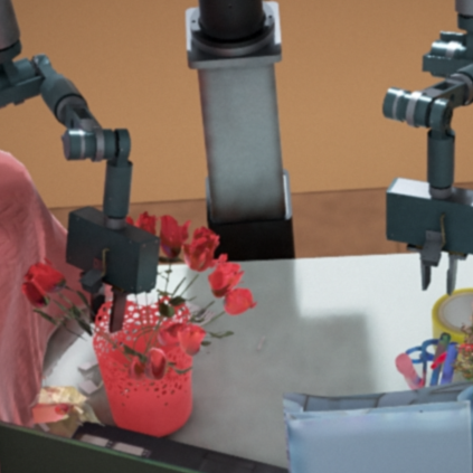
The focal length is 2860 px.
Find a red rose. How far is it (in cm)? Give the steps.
Pixel: (227, 276)
Edge pixels: (212, 293), (234, 263)
Size in the image = sqrt((234 - 212)^2 + (293 - 263)^2) = 37 px
Physical size ≈ 5.6 cm
Distance = focal length * physical size / size in the image = 2860 * 5.6 / 37 = 432.9 cm
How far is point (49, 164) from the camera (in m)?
6.205
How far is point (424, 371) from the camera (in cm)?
429.9
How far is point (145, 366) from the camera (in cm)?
412.6
